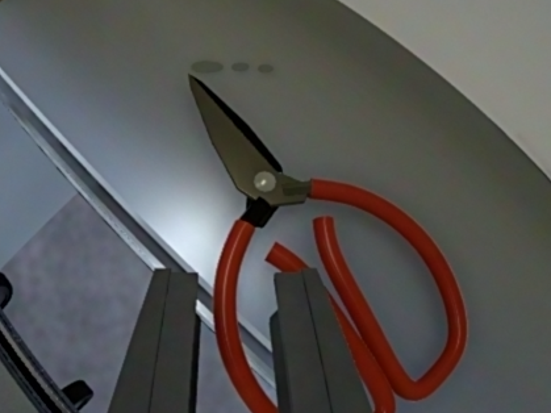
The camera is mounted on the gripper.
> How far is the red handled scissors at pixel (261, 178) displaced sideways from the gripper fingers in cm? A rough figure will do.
1 cm to the right
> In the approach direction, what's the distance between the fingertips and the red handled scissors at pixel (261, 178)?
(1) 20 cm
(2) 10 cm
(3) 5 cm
(3) 5 cm
